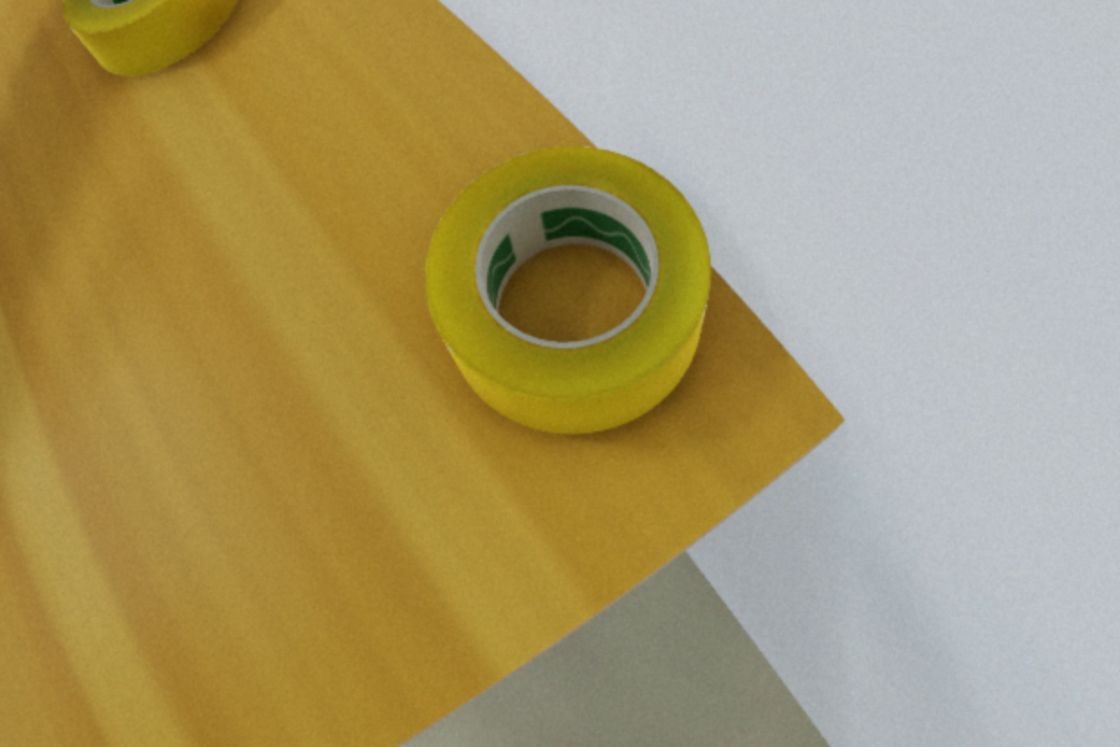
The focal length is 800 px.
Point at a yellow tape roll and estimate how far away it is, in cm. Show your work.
Position in the image: (633, 210)
Opposite edges: (568, 146), (568, 432)
Size in pixels = 432 - 146 = 286 px
Physical size: about 13.6 cm
Depth = focal length * physical size / size in pixels = 800 * 13.6 / 286 = 38.0 cm
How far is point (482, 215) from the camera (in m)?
0.365
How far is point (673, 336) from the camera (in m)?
0.330
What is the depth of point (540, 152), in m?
0.370
